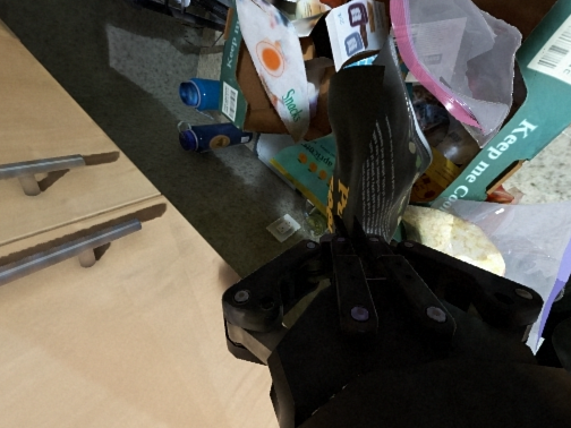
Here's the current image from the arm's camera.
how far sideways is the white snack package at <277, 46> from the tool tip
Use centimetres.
left: 7.7

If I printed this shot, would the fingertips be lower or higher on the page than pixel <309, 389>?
higher

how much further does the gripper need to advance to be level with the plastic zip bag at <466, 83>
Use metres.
0.280

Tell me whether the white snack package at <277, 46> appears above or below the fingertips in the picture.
above

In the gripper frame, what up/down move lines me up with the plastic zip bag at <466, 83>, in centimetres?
up: 14.7

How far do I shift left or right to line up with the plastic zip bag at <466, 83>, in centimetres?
right: 26.6

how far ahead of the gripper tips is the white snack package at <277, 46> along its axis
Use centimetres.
30.4

